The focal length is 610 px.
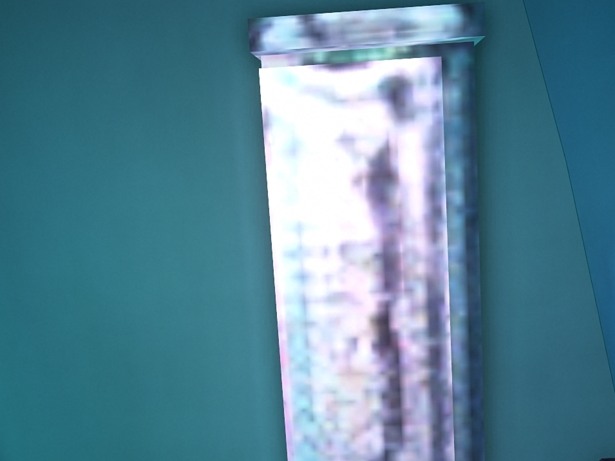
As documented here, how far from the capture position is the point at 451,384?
4.42 inches

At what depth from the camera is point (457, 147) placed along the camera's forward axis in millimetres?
108

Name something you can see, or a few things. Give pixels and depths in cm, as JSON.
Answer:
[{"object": "silver strip", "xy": [415, 313], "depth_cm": 11.0}]

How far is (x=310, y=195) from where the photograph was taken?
0.109 metres

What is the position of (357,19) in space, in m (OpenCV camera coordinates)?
(0.008, -0.035, 0.102)

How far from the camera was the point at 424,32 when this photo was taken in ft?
0.331

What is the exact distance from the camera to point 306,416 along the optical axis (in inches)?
4.53

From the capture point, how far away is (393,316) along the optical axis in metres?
0.111

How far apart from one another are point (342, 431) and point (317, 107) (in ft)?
0.196

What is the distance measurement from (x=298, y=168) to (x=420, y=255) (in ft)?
0.088

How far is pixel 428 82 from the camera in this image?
0.104 m

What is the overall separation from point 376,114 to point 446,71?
1.5cm

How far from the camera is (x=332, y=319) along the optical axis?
0.112 metres

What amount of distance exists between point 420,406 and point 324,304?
0.086 feet

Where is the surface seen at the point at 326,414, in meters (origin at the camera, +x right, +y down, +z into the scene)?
(0.003, 0.034, 0.115)
